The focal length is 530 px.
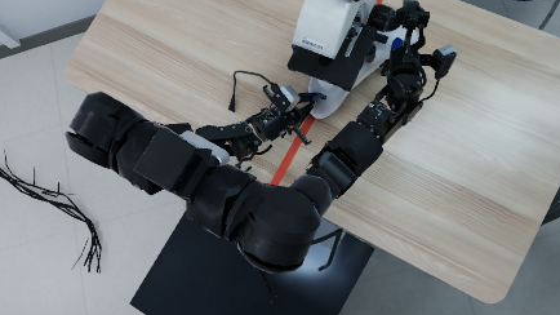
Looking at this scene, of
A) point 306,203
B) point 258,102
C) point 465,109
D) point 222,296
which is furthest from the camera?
point 222,296

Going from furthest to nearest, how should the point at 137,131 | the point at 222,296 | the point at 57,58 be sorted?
the point at 57,58 → the point at 222,296 → the point at 137,131

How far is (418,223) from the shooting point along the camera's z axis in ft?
3.75

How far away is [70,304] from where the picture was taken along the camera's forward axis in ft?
6.45

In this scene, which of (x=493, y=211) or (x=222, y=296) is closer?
(x=493, y=211)

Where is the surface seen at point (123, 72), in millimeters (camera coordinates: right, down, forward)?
(-405, -217, 1357)

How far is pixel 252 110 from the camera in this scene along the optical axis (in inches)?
50.13

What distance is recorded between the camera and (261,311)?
4.481 ft

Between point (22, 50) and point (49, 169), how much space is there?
1.868 ft

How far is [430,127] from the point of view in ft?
3.92

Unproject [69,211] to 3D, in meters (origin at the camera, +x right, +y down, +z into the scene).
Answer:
(-0.829, 0.211, 2.045)

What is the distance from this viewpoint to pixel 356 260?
1362mm

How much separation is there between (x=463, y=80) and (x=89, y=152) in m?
0.84

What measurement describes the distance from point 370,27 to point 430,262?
0.51 metres

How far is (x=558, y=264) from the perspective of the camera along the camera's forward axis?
1743 millimetres

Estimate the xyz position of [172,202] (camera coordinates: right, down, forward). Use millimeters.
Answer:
(-414, 172, 2008)

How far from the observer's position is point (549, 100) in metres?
1.17

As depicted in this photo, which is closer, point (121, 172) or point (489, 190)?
point (121, 172)

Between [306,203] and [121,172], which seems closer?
[306,203]

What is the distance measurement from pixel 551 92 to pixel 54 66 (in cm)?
191.0

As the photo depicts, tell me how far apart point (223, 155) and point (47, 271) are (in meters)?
1.52

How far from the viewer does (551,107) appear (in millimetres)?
1164

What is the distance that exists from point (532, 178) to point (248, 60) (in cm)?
69.9
